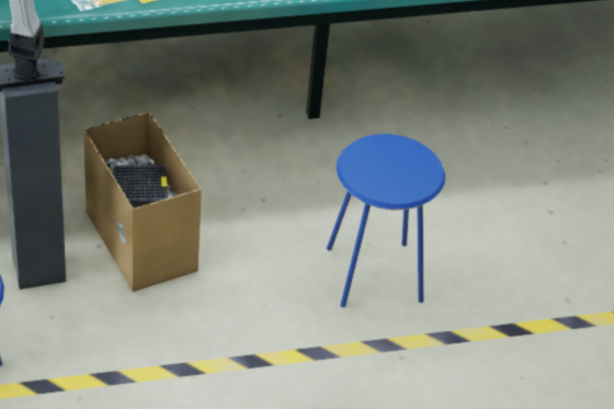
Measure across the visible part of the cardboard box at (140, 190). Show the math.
Real size ≈ 51.0 cm
Endpoints: (118, 120), (169, 280)
Apparent size = sqrt((169 - 118)^2 + (280 - 120)^2) = 168 px
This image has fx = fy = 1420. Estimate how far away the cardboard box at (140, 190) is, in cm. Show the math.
Depth = focal length * real size / apparent size = 1420 * 51.0 / 168 = 431.1 cm
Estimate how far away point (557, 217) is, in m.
4.613
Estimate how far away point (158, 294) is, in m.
4.255
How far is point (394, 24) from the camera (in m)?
5.362
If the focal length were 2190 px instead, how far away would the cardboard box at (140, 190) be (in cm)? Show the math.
Depth = focal length * real size / apparent size = 2190 * 51.0 / 168 = 664.8 cm
